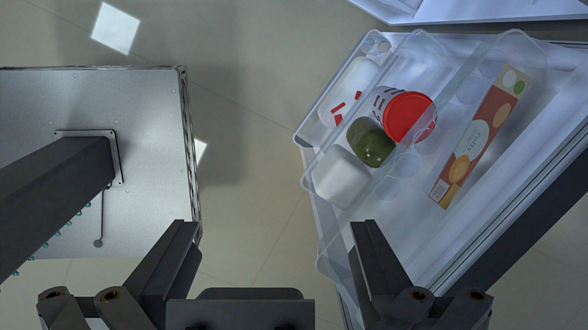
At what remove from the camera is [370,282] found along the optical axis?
0.143 meters

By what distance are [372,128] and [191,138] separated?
68.2 centimetres

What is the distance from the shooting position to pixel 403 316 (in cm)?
11.9

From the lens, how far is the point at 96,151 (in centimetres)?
103.3

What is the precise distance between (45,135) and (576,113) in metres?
1.252

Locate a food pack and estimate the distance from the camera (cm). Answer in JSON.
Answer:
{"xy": [485, 121], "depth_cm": 52.0}

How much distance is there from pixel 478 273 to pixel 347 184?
1.231 feet

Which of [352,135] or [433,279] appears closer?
[433,279]

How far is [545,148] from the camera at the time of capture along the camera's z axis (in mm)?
460

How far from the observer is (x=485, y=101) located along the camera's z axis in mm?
524

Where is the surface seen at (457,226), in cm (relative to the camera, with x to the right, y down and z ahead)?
(21.5, 8.1, 50.1)

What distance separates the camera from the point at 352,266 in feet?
0.597

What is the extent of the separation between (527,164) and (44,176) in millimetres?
890

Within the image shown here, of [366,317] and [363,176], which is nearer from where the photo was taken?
[366,317]

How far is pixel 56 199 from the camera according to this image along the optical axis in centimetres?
84.4

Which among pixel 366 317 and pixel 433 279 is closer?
pixel 366 317

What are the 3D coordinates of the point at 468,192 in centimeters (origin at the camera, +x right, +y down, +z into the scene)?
(22.9, 3.6, 49.8)

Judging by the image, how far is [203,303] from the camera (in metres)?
0.069
